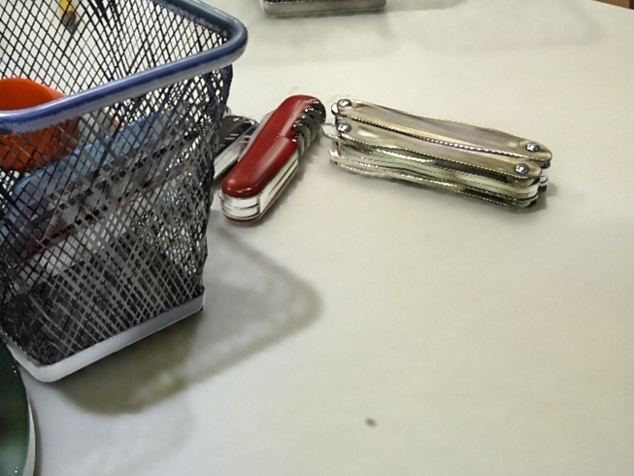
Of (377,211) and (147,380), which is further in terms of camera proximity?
(377,211)

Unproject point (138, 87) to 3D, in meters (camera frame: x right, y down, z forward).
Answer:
(-0.051, -0.043, 0.346)

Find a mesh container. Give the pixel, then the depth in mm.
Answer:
(139, 286), 403 mm

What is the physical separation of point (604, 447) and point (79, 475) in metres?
0.163

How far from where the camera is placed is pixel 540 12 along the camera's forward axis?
2.210ft

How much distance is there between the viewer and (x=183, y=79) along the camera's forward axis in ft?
1.173

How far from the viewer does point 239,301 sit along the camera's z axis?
44.2cm

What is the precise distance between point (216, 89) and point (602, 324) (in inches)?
6.52

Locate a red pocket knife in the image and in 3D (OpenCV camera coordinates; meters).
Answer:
[257,190], at (-0.023, -0.018, 0.478)

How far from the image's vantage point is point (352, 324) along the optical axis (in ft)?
1.419

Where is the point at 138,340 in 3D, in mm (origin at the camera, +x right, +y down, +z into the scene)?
(-62, 36, 421)

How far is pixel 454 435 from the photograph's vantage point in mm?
386

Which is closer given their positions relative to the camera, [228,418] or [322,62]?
[228,418]

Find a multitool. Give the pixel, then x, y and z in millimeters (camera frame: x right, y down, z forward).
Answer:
(432,143), at (48, -40, 510)

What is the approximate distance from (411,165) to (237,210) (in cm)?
8.0

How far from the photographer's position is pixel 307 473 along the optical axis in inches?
14.57

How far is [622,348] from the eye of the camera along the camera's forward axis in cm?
42.6

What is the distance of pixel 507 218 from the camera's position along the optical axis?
49.5 cm

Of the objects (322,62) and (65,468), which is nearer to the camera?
(65,468)

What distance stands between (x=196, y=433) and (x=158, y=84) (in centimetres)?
11.1
